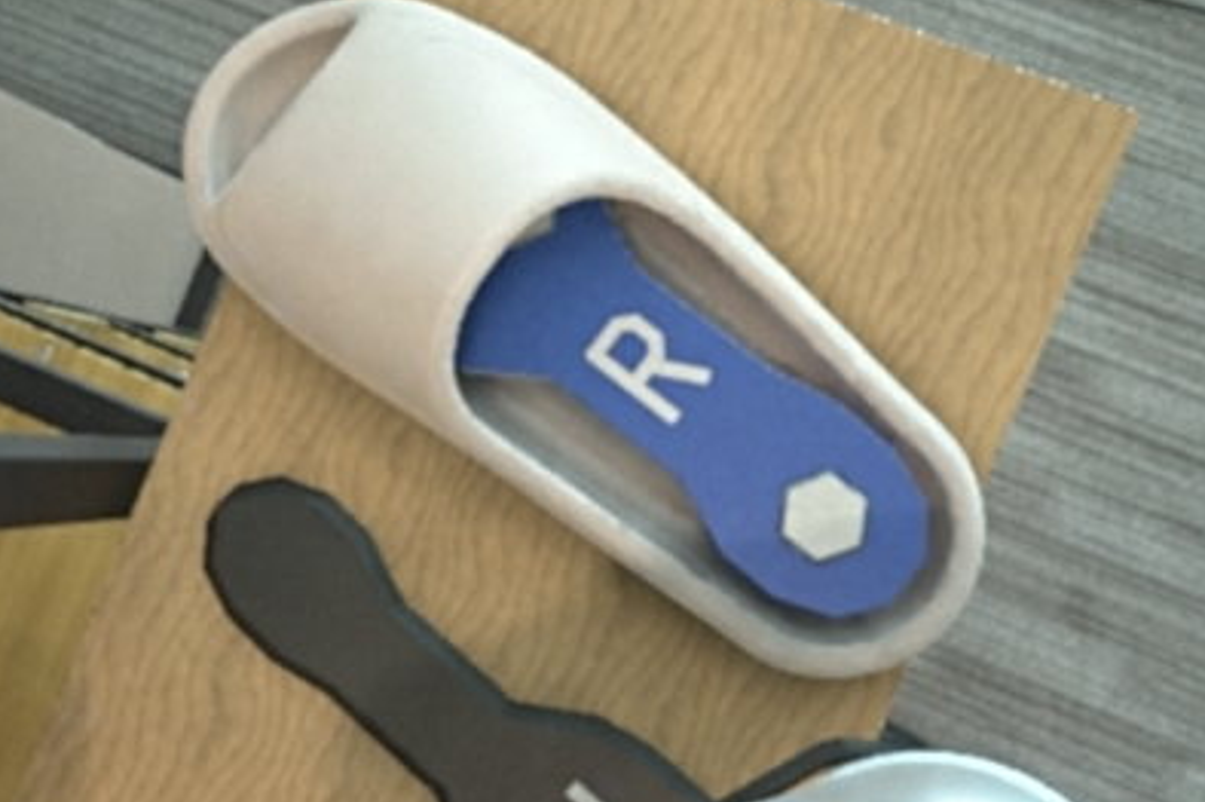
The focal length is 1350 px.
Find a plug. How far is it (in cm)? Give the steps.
Position in the image: (836, 524)
Edge pixels: (780, 533), (864, 500)
Apparent span = √((864 - 780)² + (533 - 500)²) = 90 px
True span ≈ 2.4 cm
Depth = focal length × true span / apparent span = 1350 × 2.4 / 90 = 36.0 cm
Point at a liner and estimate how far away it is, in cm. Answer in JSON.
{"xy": [292, 567], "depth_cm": 42.1}
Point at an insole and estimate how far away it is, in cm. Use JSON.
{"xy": [695, 378], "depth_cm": 37.3}
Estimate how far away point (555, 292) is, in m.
0.379
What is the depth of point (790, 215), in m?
0.408
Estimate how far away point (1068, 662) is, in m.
1.130
